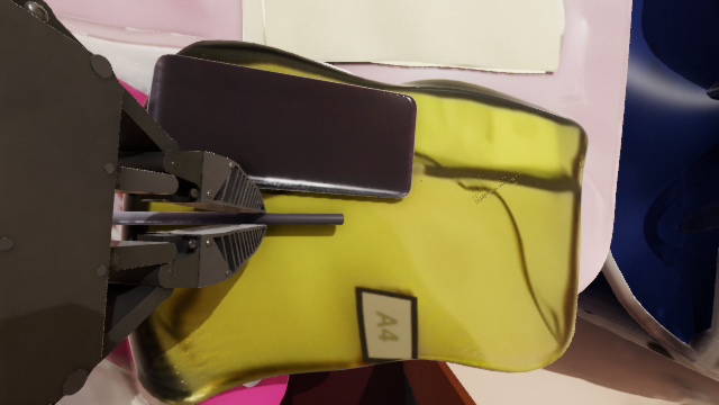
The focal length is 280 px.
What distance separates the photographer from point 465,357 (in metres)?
0.242

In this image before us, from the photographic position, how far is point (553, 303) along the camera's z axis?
24.7 centimetres

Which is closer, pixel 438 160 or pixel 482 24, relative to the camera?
pixel 438 160

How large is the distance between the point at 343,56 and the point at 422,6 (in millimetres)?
96

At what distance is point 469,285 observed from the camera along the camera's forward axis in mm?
231

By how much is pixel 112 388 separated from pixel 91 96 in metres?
0.297

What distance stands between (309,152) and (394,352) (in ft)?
0.555

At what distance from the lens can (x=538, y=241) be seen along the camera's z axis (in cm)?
23.8

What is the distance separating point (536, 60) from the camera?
301mm

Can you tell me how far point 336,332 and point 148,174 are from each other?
16.8 cm

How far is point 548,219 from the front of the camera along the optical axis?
9.49 inches

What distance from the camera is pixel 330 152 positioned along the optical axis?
19.7cm

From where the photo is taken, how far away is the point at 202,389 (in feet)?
0.679

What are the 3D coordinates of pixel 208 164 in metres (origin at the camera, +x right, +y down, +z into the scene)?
(-0.066, -0.016, 0.124)

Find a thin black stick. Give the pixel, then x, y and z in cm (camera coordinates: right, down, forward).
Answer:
[174,215], at (-11.0, 0.8, 16.9)

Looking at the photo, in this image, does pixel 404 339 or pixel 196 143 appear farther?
pixel 404 339

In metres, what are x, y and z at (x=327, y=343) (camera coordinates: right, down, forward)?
(-0.024, 0.106, 0.213)

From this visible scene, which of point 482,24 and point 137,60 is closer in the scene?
point 137,60
